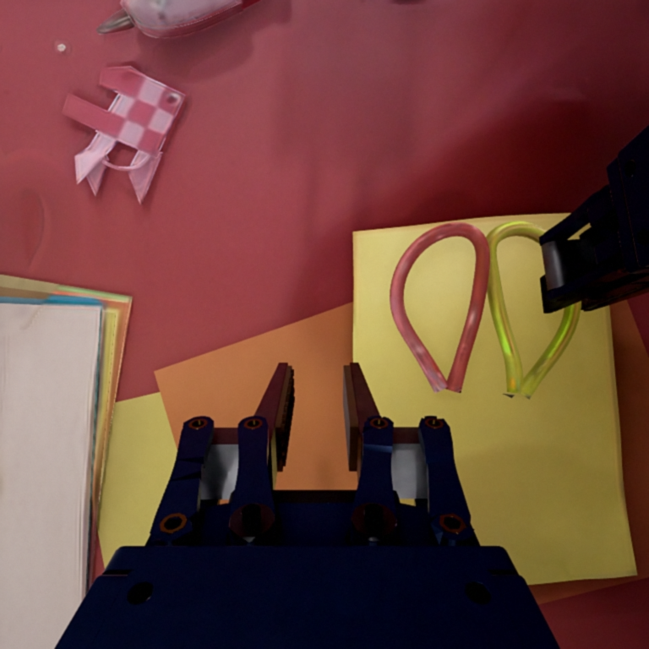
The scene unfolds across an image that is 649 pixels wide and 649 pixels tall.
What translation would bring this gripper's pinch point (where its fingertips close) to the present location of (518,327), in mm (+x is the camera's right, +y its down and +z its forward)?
(119, -28, 47)

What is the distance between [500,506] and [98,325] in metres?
0.276

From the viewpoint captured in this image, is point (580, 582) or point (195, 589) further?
point (580, 582)

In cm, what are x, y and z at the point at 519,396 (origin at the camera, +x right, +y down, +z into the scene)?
(11.5, 4.2, 23.8)

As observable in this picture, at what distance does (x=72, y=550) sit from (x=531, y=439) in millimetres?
302

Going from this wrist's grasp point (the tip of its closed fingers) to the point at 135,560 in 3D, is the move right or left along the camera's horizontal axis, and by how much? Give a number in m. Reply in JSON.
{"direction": "left", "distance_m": 0.034}

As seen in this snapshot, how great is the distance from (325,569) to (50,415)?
27.0 cm

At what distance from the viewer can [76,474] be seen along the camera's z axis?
27.1cm

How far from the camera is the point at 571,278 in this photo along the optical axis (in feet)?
0.596

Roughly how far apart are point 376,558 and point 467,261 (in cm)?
20.4

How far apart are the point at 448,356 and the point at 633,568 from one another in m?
0.154

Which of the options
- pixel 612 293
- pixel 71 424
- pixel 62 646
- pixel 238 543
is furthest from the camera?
pixel 71 424

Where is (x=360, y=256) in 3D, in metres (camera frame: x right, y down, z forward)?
(0.023, -0.044, 0.259)

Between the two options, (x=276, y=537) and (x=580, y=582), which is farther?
(x=580, y=582)

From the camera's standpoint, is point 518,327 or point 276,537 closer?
point 276,537

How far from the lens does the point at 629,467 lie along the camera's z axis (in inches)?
9.54

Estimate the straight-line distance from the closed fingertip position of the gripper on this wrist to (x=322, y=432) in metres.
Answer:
0.075

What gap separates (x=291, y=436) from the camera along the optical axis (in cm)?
26.1

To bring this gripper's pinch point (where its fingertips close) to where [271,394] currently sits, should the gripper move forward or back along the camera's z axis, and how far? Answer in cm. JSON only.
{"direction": "back", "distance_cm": 3.2}

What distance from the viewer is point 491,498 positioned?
0.757ft

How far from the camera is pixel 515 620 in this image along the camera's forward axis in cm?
6.9

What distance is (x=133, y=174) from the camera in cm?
27.6

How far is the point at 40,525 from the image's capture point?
0.272 metres

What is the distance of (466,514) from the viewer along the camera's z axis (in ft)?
0.321

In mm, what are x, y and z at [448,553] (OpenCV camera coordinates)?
(25, 46, 81)

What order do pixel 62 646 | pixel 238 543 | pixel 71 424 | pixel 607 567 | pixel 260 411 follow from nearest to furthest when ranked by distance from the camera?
1. pixel 62 646
2. pixel 238 543
3. pixel 260 411
4. pixel 607 567
5. pixel 71 424

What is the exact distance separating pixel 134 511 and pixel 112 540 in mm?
25
